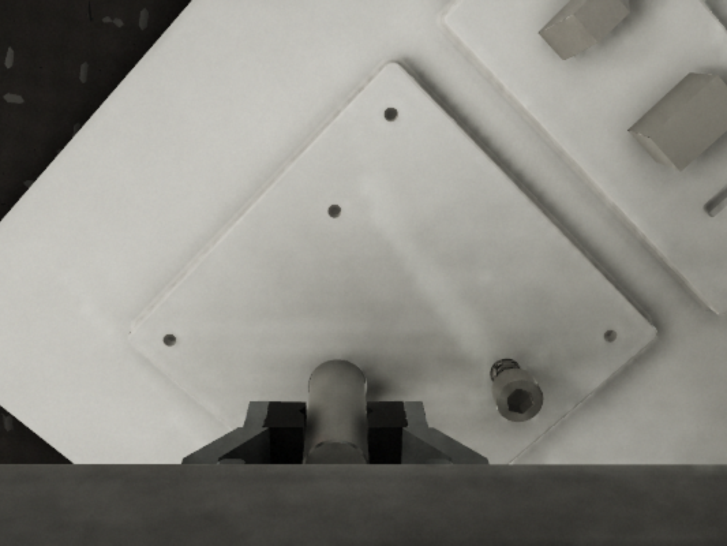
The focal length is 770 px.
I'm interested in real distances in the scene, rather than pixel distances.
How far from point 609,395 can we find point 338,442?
10.1 cm

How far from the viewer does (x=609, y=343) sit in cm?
22.6

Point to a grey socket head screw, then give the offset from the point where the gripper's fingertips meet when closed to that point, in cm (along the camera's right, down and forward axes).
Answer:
(517, 384), offset (4.8, -1.0, 0.3)

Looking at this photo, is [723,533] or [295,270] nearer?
[723,533]

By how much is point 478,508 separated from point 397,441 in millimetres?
51

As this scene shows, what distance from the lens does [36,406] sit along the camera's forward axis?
23.7 centimetres

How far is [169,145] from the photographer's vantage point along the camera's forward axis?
0.215m

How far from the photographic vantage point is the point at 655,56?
0.203 metres

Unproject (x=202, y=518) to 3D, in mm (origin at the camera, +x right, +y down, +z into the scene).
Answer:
(-28, 42, 133)

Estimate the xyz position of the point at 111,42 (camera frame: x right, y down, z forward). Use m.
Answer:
(-0.070, -0.064, 0.213)

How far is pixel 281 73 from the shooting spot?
0.210m

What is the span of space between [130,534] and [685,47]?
17.6cm

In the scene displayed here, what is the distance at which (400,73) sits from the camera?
0.202 meters

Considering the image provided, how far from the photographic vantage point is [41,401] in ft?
0.775

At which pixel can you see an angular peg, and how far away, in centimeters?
[568,30], 18.9 centimeters

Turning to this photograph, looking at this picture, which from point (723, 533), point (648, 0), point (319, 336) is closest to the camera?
point (723, 533)

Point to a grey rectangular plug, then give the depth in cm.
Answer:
(711, 109), 19.1 cm

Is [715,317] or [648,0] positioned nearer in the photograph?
[648,0]

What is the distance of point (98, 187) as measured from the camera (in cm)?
21.8

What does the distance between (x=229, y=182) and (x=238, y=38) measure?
0.039 meters
